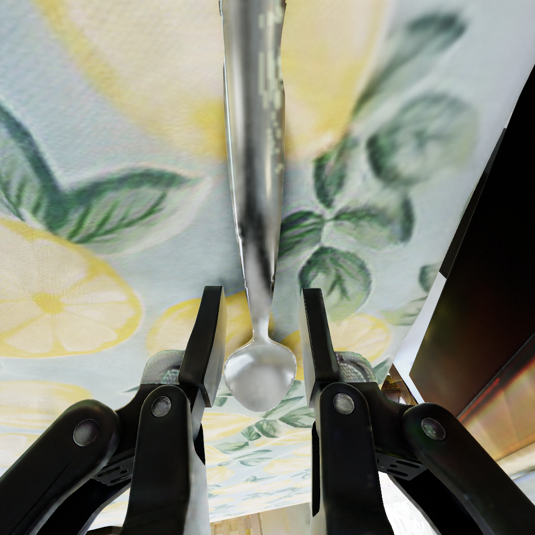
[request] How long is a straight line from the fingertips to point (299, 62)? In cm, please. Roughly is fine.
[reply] ~8cm.
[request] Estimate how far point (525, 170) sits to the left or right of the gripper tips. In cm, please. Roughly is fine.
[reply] Right 13cm.
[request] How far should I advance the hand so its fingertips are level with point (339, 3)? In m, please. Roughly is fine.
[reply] ~0.01m.
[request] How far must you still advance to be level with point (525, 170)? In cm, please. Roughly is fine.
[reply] ~6cm.
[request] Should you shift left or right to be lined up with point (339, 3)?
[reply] Right.
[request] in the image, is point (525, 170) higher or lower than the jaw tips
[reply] Higher.
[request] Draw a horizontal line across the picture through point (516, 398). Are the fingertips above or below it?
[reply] Above.
